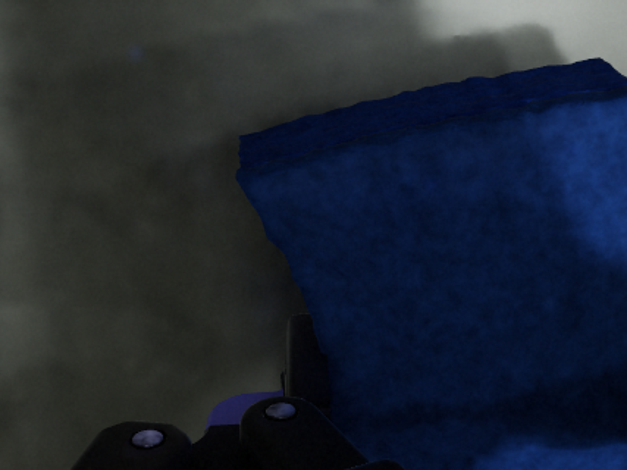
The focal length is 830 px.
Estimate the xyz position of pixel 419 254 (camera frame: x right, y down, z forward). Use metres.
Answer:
(0.017, 0.003, 0.137)

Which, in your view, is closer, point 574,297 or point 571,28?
point 574,297

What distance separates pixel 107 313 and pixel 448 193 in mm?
90

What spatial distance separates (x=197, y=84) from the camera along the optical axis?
0.170 meters

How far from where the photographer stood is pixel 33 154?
174 mm

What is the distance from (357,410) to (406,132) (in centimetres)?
5.0

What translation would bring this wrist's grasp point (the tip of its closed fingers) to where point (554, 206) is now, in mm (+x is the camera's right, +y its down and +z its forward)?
(7, -27, -35)

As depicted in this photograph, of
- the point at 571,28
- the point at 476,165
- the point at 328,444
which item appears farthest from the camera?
the point at 571,28

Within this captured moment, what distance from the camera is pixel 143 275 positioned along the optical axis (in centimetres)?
18.4

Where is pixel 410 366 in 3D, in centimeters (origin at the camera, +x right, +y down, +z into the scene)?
(1.7, 2.3, 14.3)

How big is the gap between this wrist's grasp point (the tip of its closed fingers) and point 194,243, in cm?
6.3

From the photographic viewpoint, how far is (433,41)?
168 millimetres

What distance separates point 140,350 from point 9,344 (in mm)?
28

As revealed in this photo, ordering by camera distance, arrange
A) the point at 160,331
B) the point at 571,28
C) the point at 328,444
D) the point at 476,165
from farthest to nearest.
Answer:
the point at 160,331, the point at 571,28, the point at 476,165, the point at 328,444

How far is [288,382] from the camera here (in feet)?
0.445

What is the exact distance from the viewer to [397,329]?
0.463ft

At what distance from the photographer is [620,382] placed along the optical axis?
14.6 centimetres

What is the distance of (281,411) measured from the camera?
0.387 feet

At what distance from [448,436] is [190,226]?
71 mm

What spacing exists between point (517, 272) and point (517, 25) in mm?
57

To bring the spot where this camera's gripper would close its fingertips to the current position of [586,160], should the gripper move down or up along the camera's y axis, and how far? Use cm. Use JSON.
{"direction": "up", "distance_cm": 3.4}

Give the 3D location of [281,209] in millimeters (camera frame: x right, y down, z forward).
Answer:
(-5, -4, 134)

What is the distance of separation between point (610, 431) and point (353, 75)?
8.4 centimetres

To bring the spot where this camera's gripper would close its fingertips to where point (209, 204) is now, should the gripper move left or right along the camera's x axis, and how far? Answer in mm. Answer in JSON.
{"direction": "left", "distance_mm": 55}

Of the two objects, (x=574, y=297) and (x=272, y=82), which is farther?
(x=272, y=82)

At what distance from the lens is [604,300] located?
5.53 inches

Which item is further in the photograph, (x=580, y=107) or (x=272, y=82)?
(x=272, y=82)
